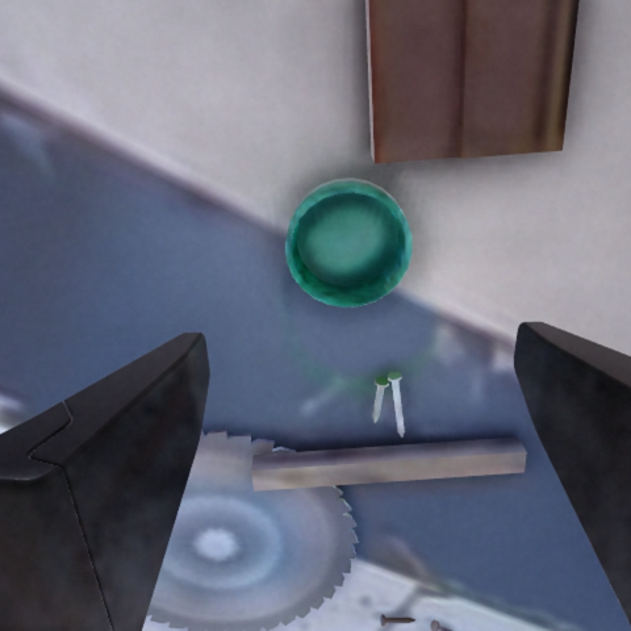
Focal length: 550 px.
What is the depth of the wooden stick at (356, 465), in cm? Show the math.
True size ~ 10.3 cm
Edges: (251, 473), (527, 454)
Apparent size = sqrt((527 - 251)**2 + (473 - 454)**2) = 277 px
Distance from the camera = focal length * true size / apparent size = 550 * 10.3 / 277 = 20.5 cm
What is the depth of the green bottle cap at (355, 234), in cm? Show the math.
True size ~ 3.9 cm
Edges: (302, 288), (392, 198)
Apparent size = sqrt((392 - 302)**2 + (288 - 198)**2) = 127 px
Distance from the camera = focal length * true size / apparent size = 550 * 3.9 / 127 = 16.9 cm
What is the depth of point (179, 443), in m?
0.09
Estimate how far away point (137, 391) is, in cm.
7.9
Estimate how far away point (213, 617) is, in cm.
25.5
